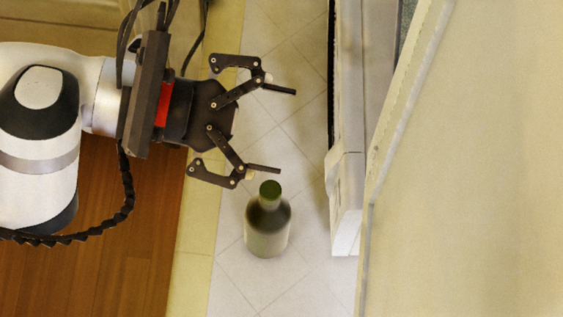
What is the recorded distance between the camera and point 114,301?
2454mm

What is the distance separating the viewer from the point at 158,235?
2511mm

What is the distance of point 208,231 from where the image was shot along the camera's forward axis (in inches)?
63.76

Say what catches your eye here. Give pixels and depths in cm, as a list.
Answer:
- dark green bottle [278,216]: 144.9 cm

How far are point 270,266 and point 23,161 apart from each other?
0.611 meters

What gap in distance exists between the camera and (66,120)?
1.071m

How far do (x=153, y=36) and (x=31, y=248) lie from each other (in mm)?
1516

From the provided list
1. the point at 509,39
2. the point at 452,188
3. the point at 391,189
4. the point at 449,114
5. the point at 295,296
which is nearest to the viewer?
the point at 509,39

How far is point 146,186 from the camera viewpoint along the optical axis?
2.552 metres

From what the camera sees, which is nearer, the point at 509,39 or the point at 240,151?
the point at 509,39

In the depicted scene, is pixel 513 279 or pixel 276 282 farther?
pixel 276 282

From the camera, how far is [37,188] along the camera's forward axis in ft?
3.590

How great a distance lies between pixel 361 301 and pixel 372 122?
316 mm

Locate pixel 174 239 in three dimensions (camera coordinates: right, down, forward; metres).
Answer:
(-0.255, 0.193, 2.509)

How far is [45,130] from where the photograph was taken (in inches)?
41.58

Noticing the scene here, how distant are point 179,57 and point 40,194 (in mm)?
1045

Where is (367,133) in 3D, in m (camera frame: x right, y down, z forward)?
(0.115, -0.033, 1.404)

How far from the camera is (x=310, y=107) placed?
66.77 inches
